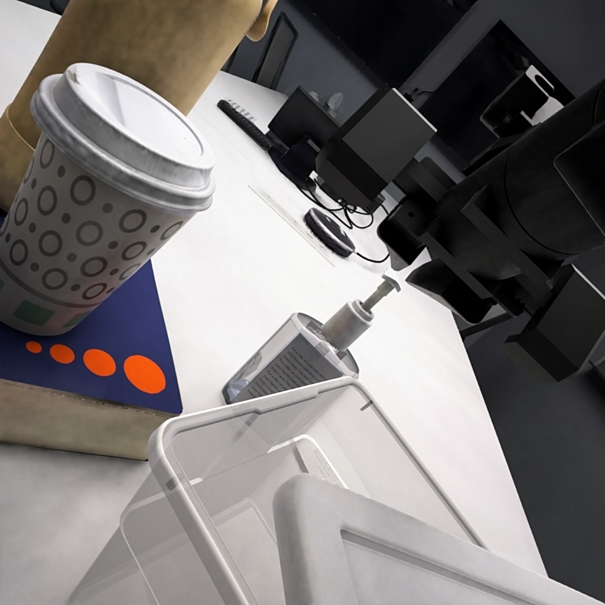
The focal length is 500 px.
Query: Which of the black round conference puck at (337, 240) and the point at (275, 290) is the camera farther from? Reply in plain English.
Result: The black round conference puck at (337, 240), I'd say.
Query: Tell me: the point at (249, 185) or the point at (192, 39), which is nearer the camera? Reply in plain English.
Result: the point at (192, 39)
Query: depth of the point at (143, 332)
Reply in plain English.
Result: The camera is 33.4 cm from the point at (143, 332).
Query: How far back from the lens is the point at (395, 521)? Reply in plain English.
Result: 23.1 cm.
